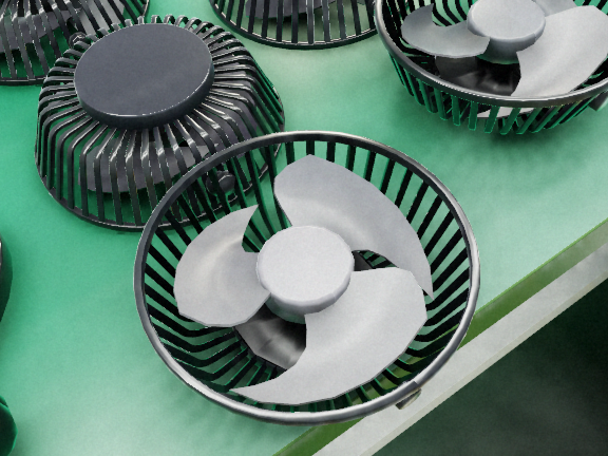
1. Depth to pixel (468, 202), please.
14.9 inches
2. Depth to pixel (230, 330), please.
13.4 inches
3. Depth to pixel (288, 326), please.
12.8 inches
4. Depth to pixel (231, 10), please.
18.2 inches
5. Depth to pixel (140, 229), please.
14.6 inches
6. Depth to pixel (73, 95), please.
14.9 inches
